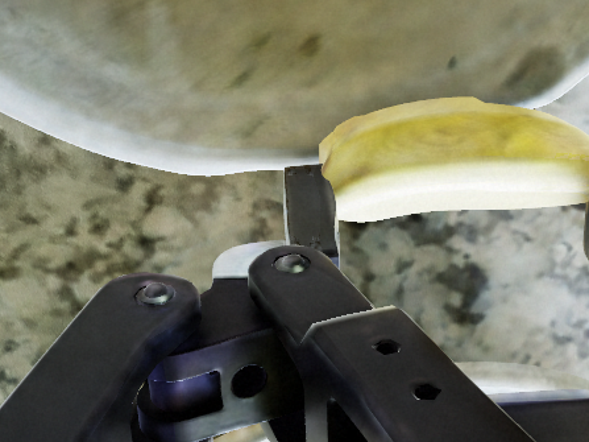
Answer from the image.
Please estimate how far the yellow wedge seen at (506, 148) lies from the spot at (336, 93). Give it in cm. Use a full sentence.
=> From the yellow wedge seen at (506, 148) to the spot at (336, 93) it is 4.9 cm.
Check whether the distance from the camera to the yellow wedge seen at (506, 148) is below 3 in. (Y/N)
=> N
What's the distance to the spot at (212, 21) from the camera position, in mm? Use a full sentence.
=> The spot at (212, 21) sits 204 mm from the camera.
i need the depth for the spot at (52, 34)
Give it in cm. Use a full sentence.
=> Relative to the camera, the spot at (52, 34) sits at a depth of 18.6 cm.
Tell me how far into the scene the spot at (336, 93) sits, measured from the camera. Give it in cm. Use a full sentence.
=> Measured from the camera, the spot at (336, 93) is 19.2 cm away.
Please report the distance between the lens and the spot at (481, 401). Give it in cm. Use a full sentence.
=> The spot at (481, 401) sits 8.9 cm from the camera.
